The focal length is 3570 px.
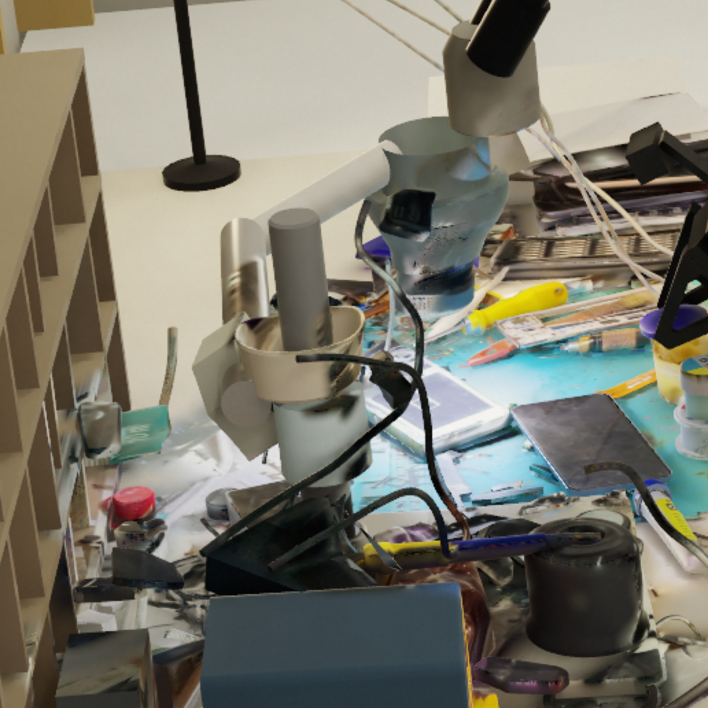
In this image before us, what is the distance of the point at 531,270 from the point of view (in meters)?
2.830

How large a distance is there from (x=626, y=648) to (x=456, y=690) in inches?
8.42

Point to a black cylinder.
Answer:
(600, 575)

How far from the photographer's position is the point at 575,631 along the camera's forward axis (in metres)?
2.194

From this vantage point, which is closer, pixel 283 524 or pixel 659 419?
pixel 283 524

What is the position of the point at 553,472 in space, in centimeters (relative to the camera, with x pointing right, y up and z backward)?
(14.0, -8.3, -250.5)

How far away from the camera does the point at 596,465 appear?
2185mm

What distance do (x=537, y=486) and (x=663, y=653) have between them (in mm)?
341

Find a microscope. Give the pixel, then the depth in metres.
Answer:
[417,187], 2.511 metres

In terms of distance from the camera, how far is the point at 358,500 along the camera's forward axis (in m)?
2.524

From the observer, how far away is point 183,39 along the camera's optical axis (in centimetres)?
309.7

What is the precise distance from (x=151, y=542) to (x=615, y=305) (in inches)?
19.46

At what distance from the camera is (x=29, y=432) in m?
2.192

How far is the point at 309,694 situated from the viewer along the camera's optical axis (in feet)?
6.618

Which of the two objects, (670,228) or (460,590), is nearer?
(460,590)

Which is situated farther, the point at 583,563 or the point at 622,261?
the point at 622,261

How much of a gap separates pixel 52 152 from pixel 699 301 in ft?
1.589

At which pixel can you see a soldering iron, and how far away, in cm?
(415,550), 218.7 cm

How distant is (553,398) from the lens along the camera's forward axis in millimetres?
2648

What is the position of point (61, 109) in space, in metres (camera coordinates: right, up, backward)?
(-0.201, 0.168, -2.449)
